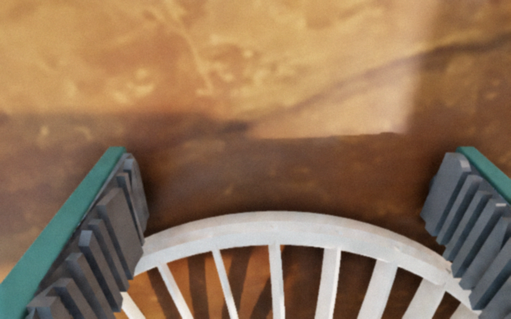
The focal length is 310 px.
The sideways correction needed to align the end effector with the spot at pixel (x=38, y=119) is 7.0 cm left.
The sideways correction needed to align the end effector with the spot at pixel (x=365, y=160) is 2.2 cm right.
The sideways correction needed to align the end effector with the spot at pixel (x=494, y=63) is 5.3 cm right.
Measured along the approach axis, the fingertips are short of the spot at pixel (x=365, y=160) by 0.6 cm.
